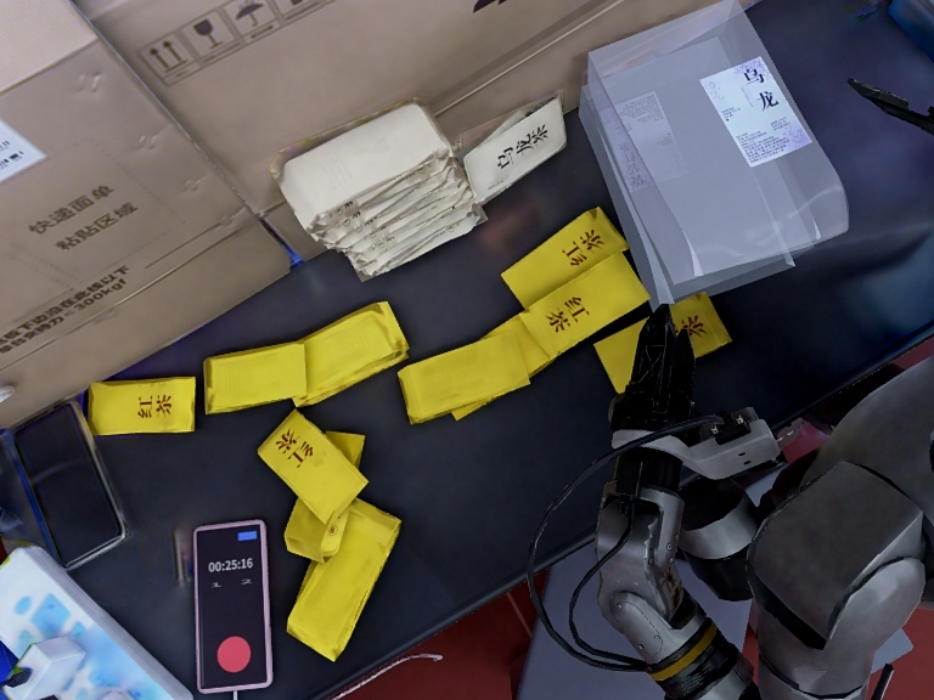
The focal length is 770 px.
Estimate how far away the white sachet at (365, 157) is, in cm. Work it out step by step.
True size ≈ 13.9 cm
Edges: (291, 207), (426, 117)
Apparent size = √((426 - 291)² + (207 - 117)²) = 162 px
Distance = focal length · true size / apparent size = 770 · 13.9 / 162 = 66.1 cm
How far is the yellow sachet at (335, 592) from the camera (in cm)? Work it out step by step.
True size ≈ 11.2 cm
Edges: (309, 646), (365, 534)
Apparent size = √((365 - 309)² + (646 - 534)²) = 125 px
Distance = focal length · true size / apparent size = 770 · 11.2 / 125 = 69.0 cm
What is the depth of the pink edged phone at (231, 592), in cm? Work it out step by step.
True size ≈ 15.7 cm
Edges: (229, 522), (235, 690)
Apparent size = √((235 - 229)² + (690 - 522)²) = 168 px
Distance = focal length · true size / apparent size = 770 · 15.7 / 168 = 72.0 cm
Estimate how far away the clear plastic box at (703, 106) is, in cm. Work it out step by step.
True size ≈ 24.6 cm
Edges: (670, 20), (762, 258)
Apparent size = √((762 - 670)² + (258 - 20)²) = 255 px
Distance = focal length · true size / apparent size = 770 · 24.6 / 255 = 74.3 cm
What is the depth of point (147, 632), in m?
0.766
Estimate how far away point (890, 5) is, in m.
0.832
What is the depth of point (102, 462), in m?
0.799
